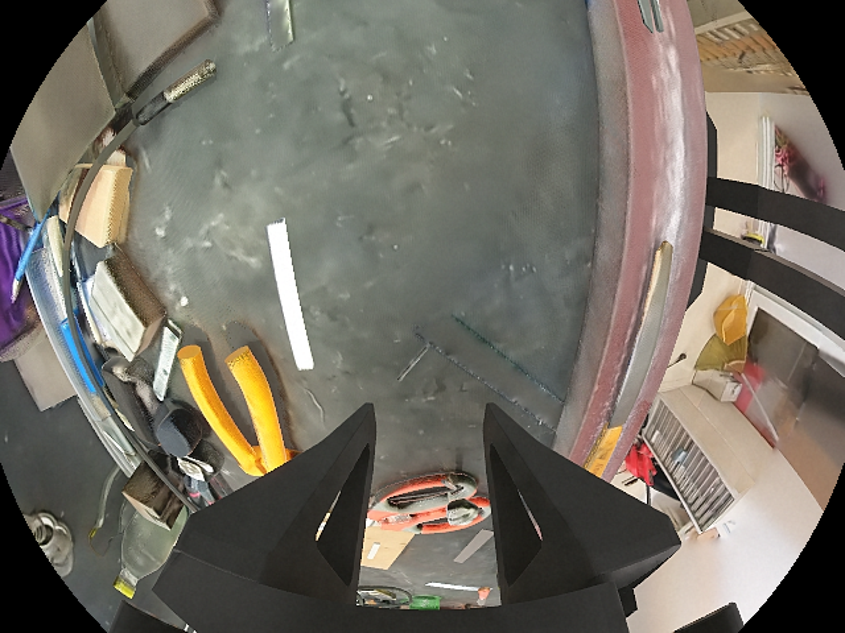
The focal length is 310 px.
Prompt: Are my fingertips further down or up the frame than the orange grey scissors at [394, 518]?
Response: up

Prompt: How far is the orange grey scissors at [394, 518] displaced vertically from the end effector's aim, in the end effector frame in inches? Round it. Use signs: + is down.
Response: +7

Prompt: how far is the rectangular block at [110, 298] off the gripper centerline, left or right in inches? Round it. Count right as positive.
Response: -8

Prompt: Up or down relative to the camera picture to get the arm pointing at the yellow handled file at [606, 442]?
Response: down

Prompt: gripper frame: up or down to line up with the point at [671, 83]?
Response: up

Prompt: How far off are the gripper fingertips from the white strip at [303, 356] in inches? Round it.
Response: 3

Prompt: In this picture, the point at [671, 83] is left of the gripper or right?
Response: right

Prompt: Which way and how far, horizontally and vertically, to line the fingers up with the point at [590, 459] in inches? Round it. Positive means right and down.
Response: +4, +3

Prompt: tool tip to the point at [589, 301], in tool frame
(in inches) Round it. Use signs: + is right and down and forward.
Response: +3, -1, +2

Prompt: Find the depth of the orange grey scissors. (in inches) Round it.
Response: 9

